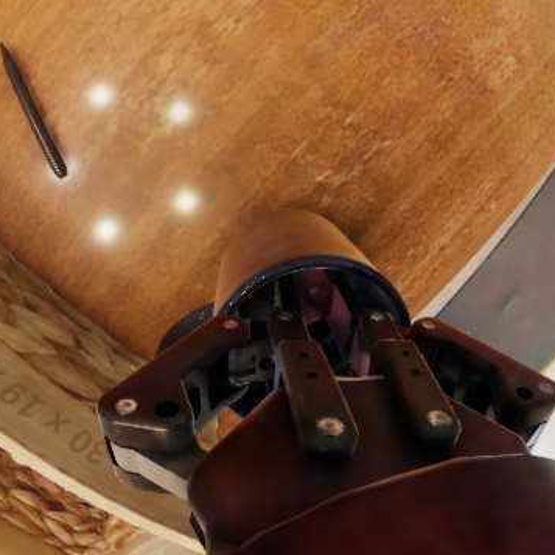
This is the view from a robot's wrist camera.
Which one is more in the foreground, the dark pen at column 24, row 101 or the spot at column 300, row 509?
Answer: The spot at column 300, row 509.
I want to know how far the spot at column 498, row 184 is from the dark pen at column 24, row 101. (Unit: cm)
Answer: About 30.5 cm, straight-line.
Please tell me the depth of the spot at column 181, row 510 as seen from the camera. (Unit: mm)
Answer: The camera is 161 mm from the spot at column 181, row 510.
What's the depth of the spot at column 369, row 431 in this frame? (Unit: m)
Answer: Somewhere near 0.080 m.
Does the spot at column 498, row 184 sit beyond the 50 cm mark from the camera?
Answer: no
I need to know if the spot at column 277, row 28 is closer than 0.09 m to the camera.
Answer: no
